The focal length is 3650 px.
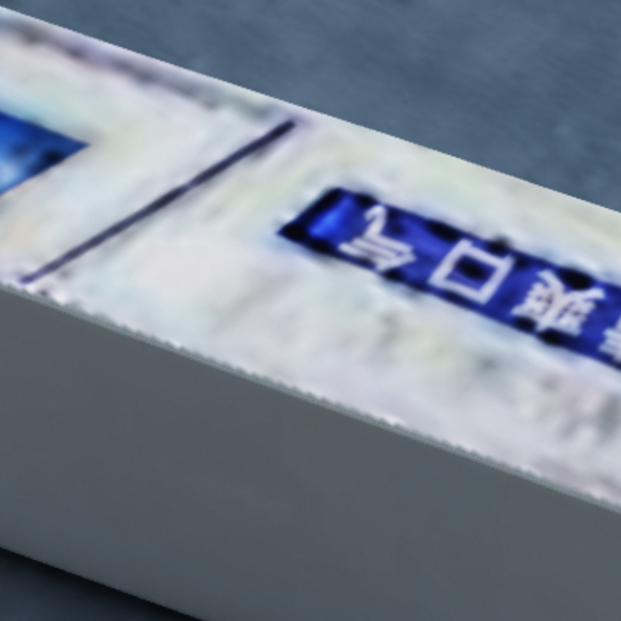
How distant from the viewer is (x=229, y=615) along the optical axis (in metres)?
0.46

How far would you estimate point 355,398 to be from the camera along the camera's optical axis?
438 mm

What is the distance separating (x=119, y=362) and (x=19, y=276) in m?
0.02

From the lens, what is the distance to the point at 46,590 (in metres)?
0.47

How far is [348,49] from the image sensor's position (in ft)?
1.84

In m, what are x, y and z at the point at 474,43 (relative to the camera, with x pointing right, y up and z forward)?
(0.025, 0.042, 0.567)

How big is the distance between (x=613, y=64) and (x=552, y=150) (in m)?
0.03

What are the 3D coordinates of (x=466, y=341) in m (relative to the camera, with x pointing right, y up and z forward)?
(0.019, -0.004, 0.448)

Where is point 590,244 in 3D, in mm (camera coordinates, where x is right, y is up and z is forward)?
(36, 8, 466)

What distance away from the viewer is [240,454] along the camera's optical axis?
1.463 feet

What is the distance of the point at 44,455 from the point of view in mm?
456

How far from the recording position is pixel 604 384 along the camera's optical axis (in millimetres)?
447

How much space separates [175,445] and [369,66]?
12.5 centimetres

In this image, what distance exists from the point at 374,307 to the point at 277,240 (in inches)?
0.62

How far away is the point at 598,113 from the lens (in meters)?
0.56

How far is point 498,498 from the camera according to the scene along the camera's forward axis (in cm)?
43.8

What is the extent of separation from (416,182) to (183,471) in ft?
0.16
